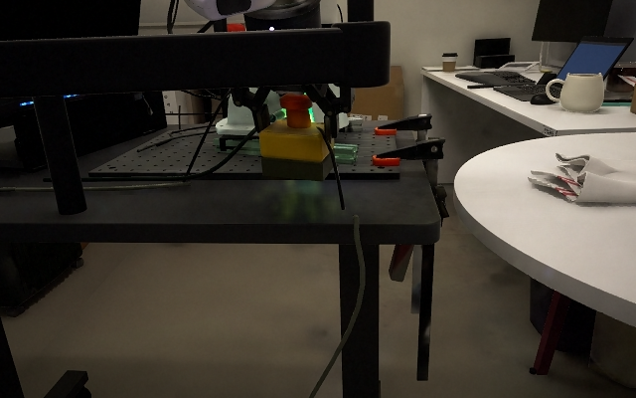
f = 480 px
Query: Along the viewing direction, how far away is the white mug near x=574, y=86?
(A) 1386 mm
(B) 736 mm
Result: A
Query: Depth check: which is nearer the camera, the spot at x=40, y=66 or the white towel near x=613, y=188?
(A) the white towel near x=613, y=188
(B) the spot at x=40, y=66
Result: B
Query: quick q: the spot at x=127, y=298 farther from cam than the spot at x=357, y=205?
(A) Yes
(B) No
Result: A
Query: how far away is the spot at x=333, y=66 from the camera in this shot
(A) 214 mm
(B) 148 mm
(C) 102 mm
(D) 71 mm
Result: A
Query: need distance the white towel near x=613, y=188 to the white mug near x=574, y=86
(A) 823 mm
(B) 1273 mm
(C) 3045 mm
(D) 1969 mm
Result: A
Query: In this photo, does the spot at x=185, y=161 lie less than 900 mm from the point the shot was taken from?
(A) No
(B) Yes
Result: B
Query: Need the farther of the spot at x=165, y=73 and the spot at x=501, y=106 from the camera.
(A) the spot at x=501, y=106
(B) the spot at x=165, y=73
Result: A
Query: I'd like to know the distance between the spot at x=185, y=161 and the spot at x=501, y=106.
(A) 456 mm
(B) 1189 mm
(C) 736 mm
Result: B
